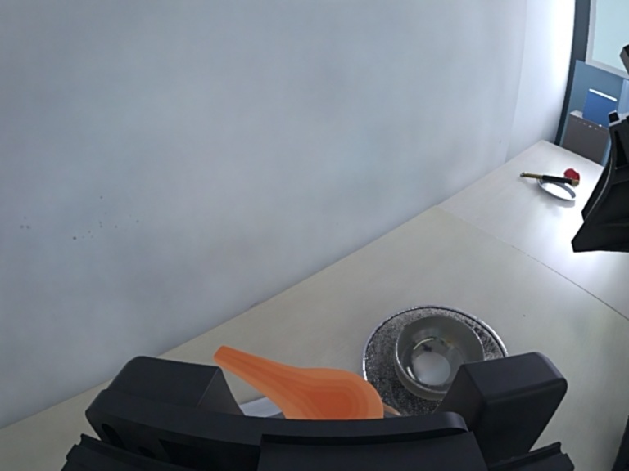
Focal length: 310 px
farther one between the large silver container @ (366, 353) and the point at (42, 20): the large silver container @ (366, 353)
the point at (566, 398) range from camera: 34.4 centimeters
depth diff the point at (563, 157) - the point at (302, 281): 66.6 centimeters
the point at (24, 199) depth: 24.0 centimeters
